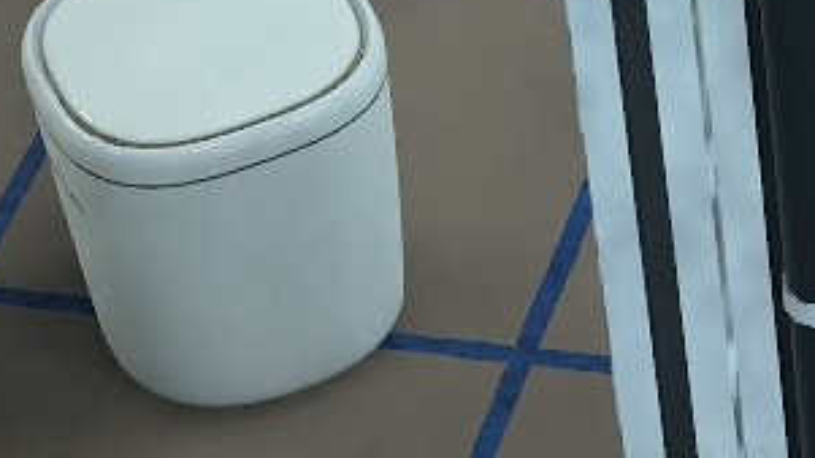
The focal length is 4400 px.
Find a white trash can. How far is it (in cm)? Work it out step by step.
Pixel: (266, 180)
Opposite edges: (65, 216), (392, 118)
Size in pixels = √((392 − 65)² + (216 − 118)²) = 341 px
Actual size ≈ 13.2 cm
Distance = focal length × actual size / size in pixels = 4400 × 13.2 / 341 = 170.3 cm
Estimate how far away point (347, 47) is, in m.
1.67
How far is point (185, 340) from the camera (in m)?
1.69
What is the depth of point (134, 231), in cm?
165.6
